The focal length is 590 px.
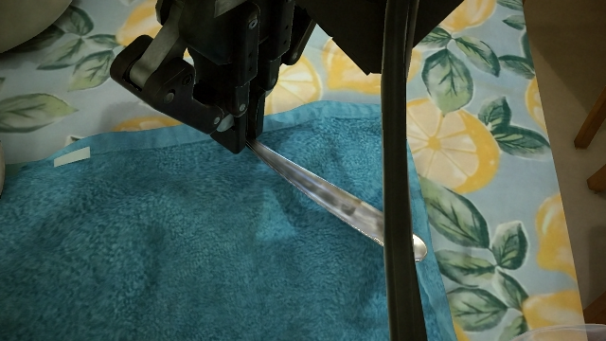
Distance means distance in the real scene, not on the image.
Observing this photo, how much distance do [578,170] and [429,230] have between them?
1181 millimetres

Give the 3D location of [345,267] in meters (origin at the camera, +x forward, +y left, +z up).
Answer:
(0.308, -0.022, -0.051)

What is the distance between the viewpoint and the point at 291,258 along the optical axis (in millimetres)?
323

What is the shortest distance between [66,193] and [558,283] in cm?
28.2

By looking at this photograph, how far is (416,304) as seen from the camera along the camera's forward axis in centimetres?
10.2

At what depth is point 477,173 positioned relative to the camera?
14.83 inches

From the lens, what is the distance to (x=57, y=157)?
1.122 feet

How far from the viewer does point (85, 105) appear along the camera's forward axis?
1.228 ft

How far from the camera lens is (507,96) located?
0.420 metres

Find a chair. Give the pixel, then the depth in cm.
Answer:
(589, 125), 135.7 cm

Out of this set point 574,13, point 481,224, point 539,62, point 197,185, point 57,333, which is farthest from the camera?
point 574,13

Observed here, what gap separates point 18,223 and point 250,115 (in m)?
0.139

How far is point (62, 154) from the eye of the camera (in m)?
0.342

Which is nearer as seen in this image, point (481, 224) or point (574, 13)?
point (481, 224)

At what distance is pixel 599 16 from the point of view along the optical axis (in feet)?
5.657

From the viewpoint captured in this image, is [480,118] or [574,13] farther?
[574,13]

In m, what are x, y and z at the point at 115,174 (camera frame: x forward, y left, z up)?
(0.341, 0.108, -0.002)
